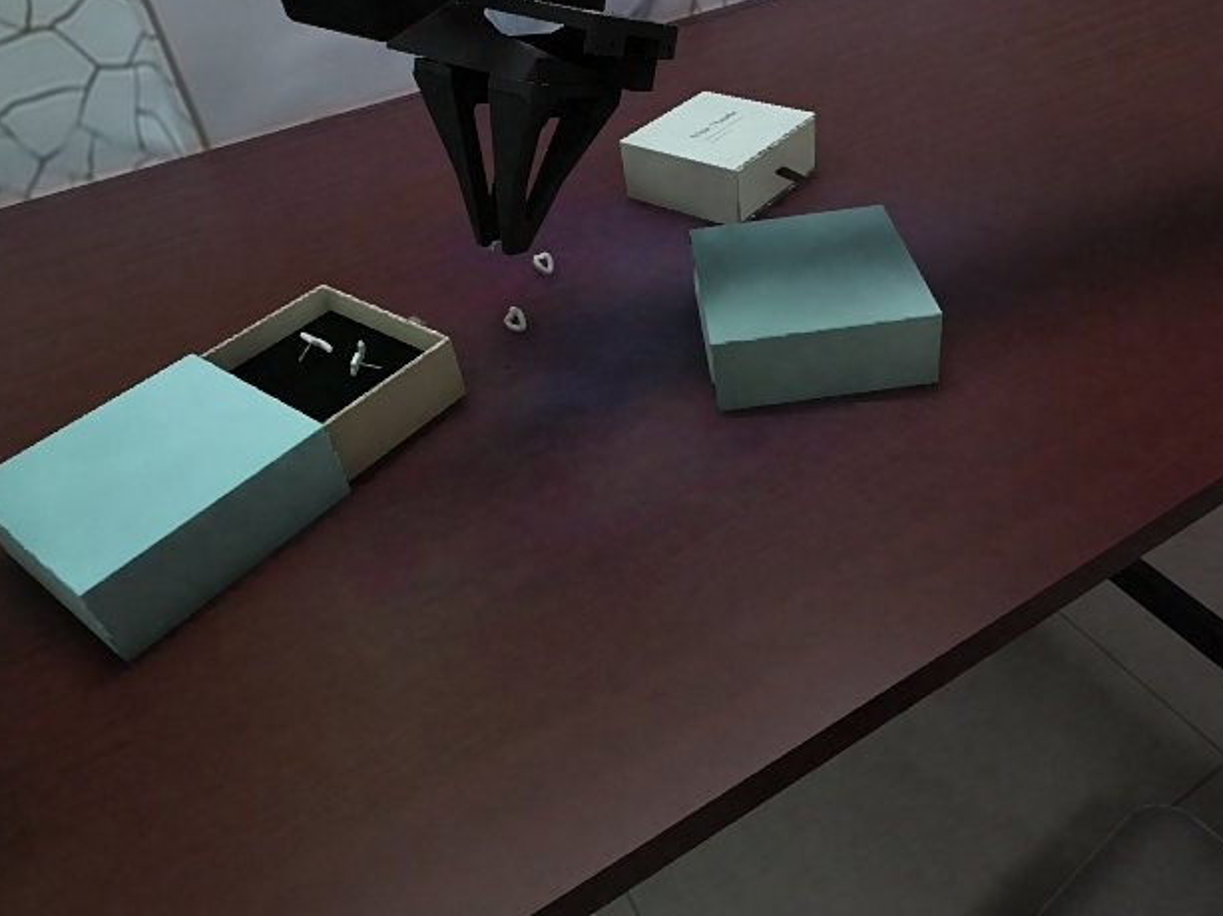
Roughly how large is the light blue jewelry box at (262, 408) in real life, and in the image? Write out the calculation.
Real span ≈ 16.5 cm
Endpoints: (38, 580), (388, 312)
Span in pixels = √((388 - 38)² + (580 - 312)²) = 441 px
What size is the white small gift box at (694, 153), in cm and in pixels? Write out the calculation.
Real span ≈ 10.6 cm
Endpoints: (622, 139), (808, 176)
Span in pixels = √((808 - 622)² + (176 - 139)²) = 190 px
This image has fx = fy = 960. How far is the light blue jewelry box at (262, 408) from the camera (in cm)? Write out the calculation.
Depth = focal length × real span / span in pixels = 960 × 16.5 / 441 = 35.9 cm
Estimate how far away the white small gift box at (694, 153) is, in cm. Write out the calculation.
Depth = focal length × real span / span in pixels = 960 × 10.6 / 190 = 53.6 cm
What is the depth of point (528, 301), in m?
0.48
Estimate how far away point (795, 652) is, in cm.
29.8
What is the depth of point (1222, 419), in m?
0.36
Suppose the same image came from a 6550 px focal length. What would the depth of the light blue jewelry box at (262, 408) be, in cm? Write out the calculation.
Depth = focal length × real span / span in pixels = 6550 × 16.5 / 441 = 245.1 cm
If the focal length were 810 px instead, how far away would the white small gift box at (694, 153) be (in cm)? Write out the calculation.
Depth = focal length × real span / span in pixels = 810 × 10.6 / 190 = 45.2 cm
